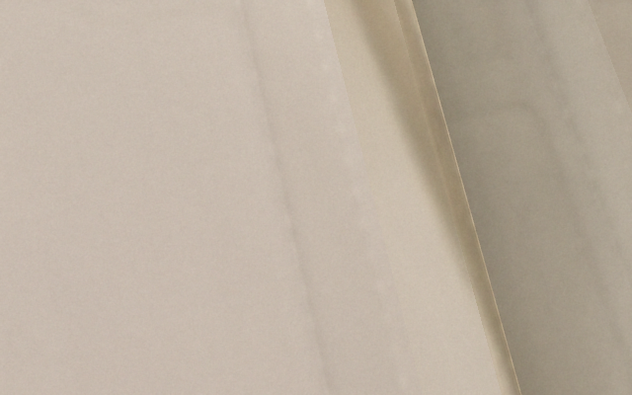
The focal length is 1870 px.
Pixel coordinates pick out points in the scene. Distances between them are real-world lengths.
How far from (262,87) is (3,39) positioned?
6.2 centimetres

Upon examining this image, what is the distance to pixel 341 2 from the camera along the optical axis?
1.400 feet

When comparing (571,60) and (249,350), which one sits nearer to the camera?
(249,350)

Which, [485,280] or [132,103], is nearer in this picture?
[485,280]

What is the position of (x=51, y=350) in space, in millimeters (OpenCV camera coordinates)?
(-56, 32, 395)

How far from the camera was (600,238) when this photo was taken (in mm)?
577

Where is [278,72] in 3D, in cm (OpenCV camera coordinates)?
(-0.8, -2.8, 42.3)

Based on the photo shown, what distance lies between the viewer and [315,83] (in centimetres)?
41.8

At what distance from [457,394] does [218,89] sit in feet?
0.30

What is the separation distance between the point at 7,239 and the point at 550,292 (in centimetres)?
21.4

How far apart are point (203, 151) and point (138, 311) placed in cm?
4.1

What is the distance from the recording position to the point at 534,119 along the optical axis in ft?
1.96

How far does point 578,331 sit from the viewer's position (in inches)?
22.19

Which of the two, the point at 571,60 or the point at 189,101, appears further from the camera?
the point at 571,60

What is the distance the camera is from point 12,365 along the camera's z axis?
0.39 m

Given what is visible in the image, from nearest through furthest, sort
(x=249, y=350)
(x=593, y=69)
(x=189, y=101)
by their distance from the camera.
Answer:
(x=249, y=350)
(x=189, y=101)
(x=593, y=69)

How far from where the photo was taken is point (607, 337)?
1.845 feet

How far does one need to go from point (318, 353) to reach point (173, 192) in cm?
5.0

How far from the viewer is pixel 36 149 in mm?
418

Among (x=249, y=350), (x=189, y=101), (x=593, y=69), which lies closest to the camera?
(x=249, y=350)

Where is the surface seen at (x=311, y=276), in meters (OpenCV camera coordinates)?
(-0.001, 0.017, 0.401)

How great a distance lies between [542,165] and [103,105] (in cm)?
20.5

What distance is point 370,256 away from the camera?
1.301ft
